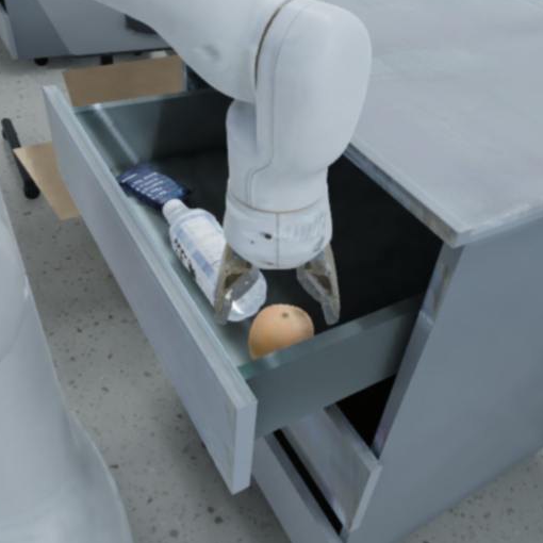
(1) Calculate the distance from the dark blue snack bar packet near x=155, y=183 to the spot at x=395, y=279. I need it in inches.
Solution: Around 14.5 in.
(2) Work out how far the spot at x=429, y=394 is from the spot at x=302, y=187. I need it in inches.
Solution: Around 13.2 in.
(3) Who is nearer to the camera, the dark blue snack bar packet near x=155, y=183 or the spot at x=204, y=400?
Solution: The spot at x=204, y=400.
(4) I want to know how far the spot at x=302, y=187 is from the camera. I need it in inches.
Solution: Around 16.9 in.
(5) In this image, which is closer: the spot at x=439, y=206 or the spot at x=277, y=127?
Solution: The spot at x=277, y=127.
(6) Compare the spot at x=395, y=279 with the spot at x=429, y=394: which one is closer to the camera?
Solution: The spot at x=429, y=394.
